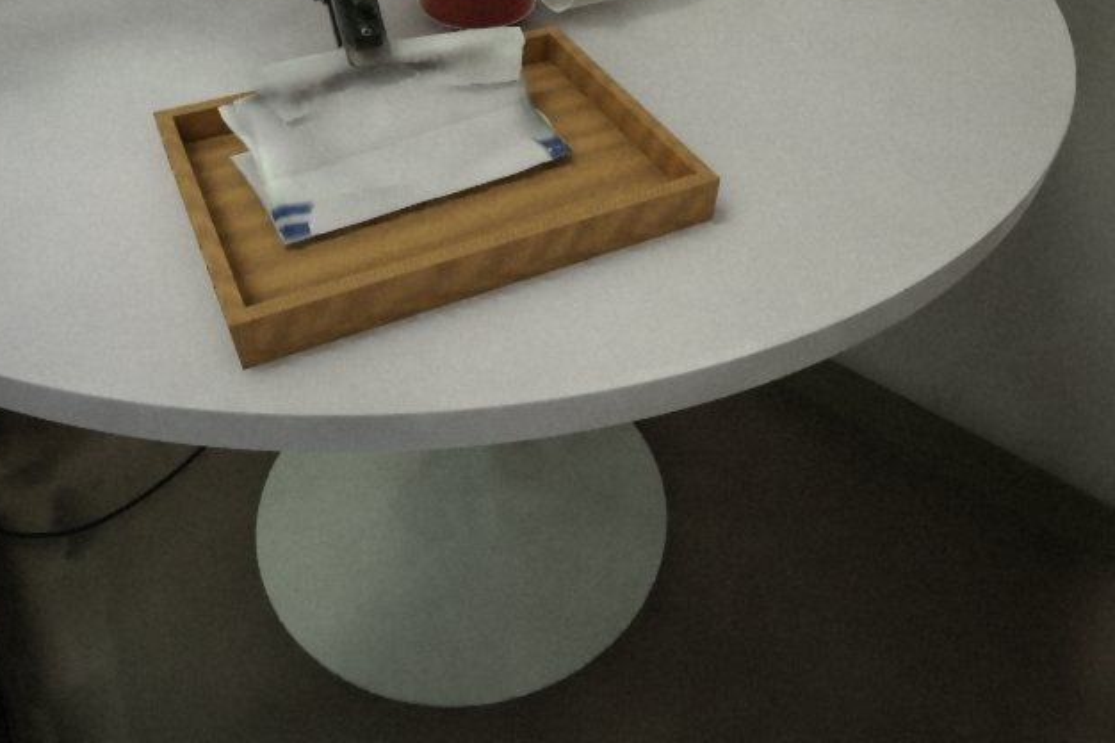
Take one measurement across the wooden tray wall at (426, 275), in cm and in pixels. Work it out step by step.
True size: about 21.3 cm
Edge pixels: (252, 328), (705, 193)
Size in pixels = sqrt((705 - 252)^2 + (328 - 193)^2) = 473 px
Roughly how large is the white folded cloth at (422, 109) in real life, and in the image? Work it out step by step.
True size: about 15.4 cm
Edge pixels: (237, 166), (525, 78)
Size in pixels = sqrt((525 - 237)^2 + (166 - 78)^2) = 301 px
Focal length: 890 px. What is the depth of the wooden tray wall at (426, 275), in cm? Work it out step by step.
Depth = focal length * true size / size in pixels = 890 * 21.3 / 473 = 40.1 cm
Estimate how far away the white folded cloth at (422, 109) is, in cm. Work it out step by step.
Depth = focal length * true size / size in pixels = 890 * 15.4 / 301 = 45.5 cm
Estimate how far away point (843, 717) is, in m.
1.00
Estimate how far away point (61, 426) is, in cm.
126.9
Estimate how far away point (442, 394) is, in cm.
35.4
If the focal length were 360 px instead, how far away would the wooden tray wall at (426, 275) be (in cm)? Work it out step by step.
Depth = focal length * true size / size in pixels = 360 * 21.3 / 473 = 16.2 cm
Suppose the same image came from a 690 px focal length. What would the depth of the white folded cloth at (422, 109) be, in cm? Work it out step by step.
Depth = focal length * true size / size in pixels = 690 * 15.4 / 301 = 35.3 cm
